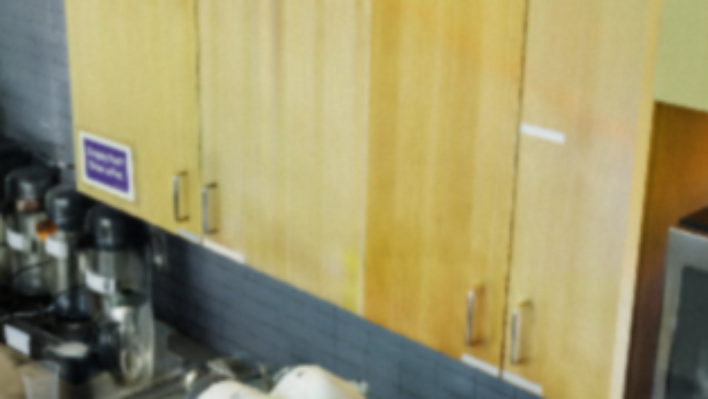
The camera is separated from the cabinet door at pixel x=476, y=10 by 1.78 m.
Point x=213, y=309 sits 2.97 m from the camera.
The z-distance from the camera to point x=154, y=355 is 2.97 m.
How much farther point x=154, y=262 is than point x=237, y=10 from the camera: 0.93 m.
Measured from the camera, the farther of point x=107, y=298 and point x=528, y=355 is point x=107, y=298.
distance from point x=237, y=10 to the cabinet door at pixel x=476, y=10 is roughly 0.56 m
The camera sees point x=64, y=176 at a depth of 3.34 m.
